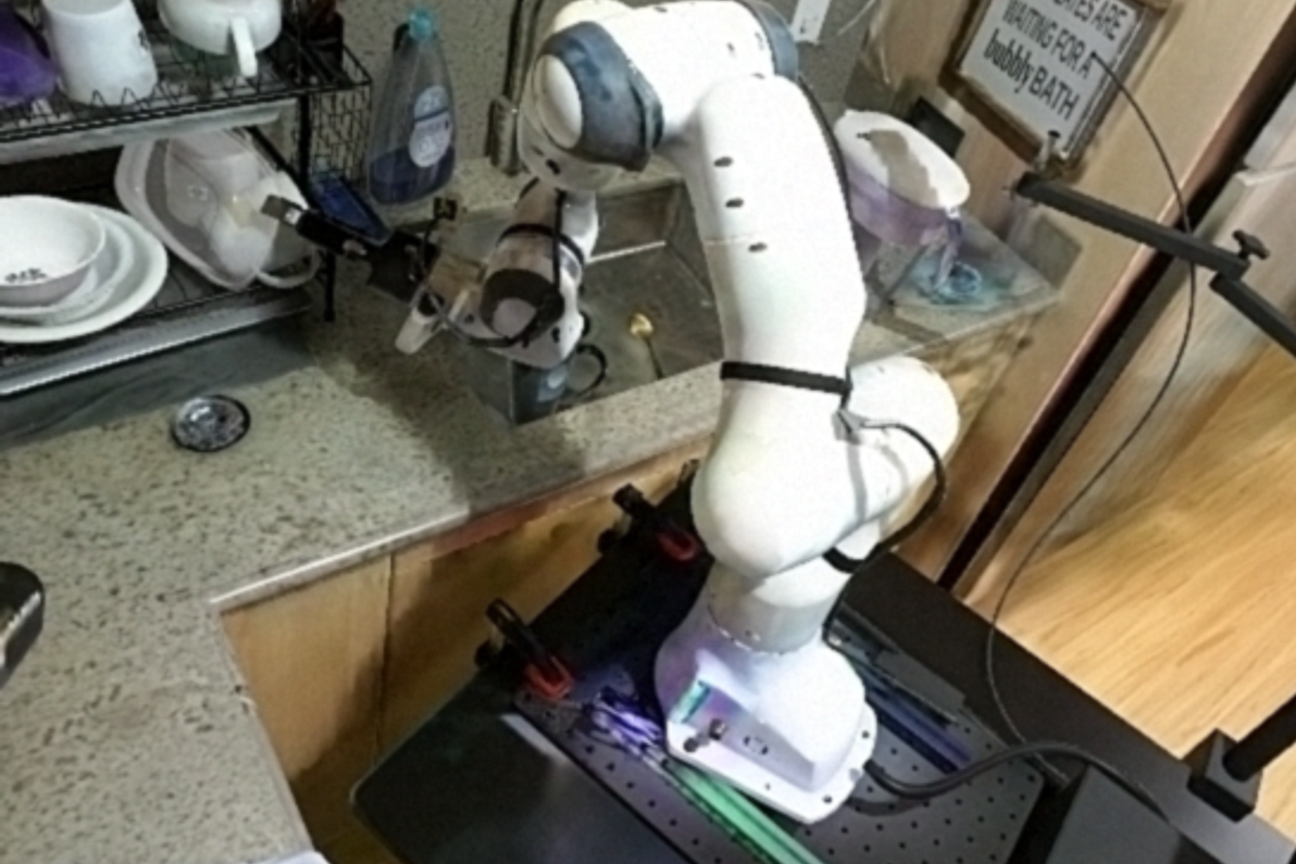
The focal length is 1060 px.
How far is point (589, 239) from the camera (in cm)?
117.3
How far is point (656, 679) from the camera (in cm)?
101.2
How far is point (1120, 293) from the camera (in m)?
1.726
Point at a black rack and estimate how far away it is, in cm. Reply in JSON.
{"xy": [301, 58], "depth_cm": 111.6}
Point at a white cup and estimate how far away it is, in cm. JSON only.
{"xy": [98, 10], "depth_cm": 97.0}
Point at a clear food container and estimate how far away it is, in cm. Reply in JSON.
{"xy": [175, 189], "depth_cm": 114.6}
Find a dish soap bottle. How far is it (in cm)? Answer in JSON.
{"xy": [410, 108], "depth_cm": 137.6}
